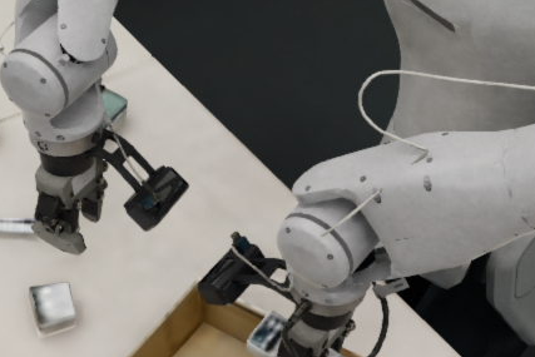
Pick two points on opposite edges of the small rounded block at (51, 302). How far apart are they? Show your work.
True span: about 5.7 cm
Opposite edges: (47, 284), (58, 332)
Span in the image = sqrt((58 - 47)^2 + (332 - 284)^2) = 49 px
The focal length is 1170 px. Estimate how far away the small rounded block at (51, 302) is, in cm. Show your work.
Distance = focal length * true span / span in the image = 1170 * 5.7 / 49 = 136.1 cm
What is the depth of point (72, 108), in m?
1.193
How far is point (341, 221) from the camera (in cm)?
95.9
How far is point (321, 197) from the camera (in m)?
0.980
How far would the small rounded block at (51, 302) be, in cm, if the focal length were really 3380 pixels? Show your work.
Distance = focal length * true span / span in the image = 3380 * 5.7 / 49 = 393.2 cm
